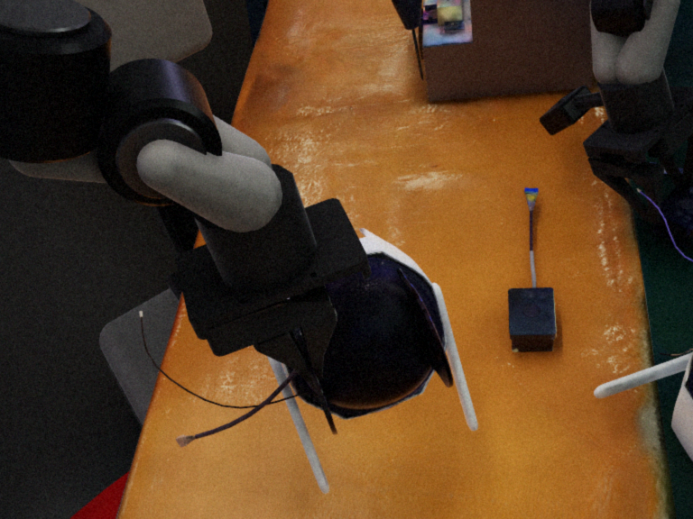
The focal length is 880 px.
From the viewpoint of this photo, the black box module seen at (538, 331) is 30.4 inches away.
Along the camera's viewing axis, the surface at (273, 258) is 18.1 inches out.
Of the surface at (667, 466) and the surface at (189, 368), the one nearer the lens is the surface at (667, 466).
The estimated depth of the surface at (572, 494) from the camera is 27.7 inches.
